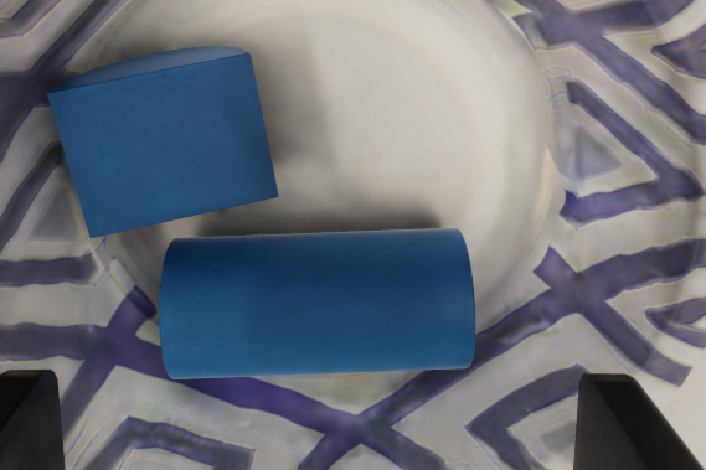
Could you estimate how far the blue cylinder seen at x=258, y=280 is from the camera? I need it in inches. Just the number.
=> 5.5
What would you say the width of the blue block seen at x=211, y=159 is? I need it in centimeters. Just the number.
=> 3.7
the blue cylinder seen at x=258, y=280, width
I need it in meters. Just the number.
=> 0.027
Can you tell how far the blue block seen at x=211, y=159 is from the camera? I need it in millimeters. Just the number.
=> 139
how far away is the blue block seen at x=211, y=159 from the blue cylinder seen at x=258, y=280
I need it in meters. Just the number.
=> 0.025
